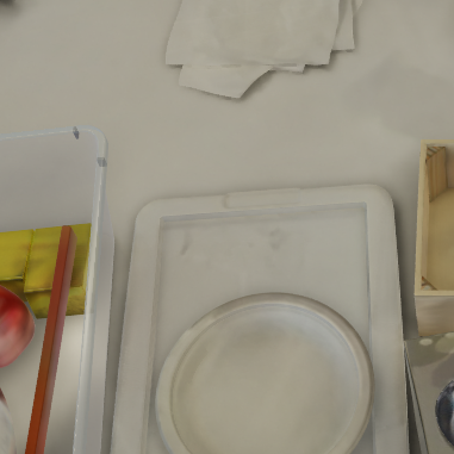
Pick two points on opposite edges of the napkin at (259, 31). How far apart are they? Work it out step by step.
Real size ~ 16.1 cm
Endpoints: (171, 31), (352, 31)
Apparent size = 352 - 171 = 181 px
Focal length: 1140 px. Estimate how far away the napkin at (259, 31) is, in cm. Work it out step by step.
Depth = focal length * real size / apparent size = 1140 * 16.1 / 181 = 101.4 cm
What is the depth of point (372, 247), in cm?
85.3
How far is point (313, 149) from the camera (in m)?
0.92
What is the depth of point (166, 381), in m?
0.79
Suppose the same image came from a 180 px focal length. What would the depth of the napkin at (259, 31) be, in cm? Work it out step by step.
Depth = focal length * real size / apparent size = 180 * 16.1 / 181 = 16.0 cm
